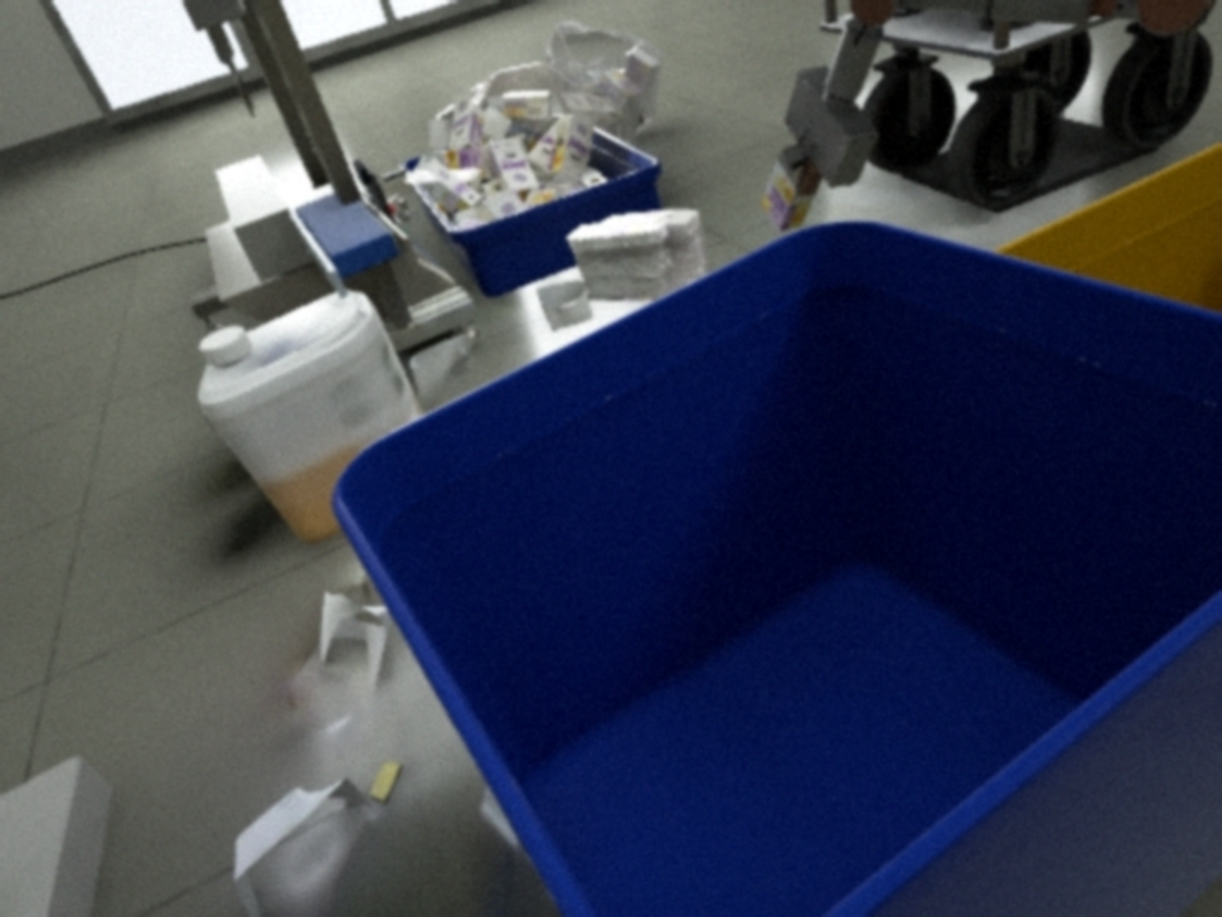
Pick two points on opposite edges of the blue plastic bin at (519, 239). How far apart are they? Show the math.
Physical size ≈ 45.3 cm
Opposite edges: (445, 243), (658, 177)
Size in the image = √((658 - 445)² + (243 - 177)²) = 223 px
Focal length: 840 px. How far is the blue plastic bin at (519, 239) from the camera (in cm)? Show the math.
Distance from the camera = focal length · physical size / size in the image = 840 · 45.3 / 223 = 170.6 cm
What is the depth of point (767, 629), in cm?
82.7
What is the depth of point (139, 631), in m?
1.066
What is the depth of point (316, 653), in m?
0.961
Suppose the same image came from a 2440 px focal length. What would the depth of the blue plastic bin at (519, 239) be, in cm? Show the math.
Distance from the camera = focal length · physical size / size in the image = 2440 · 45.3 / 223 = 495.7 cm
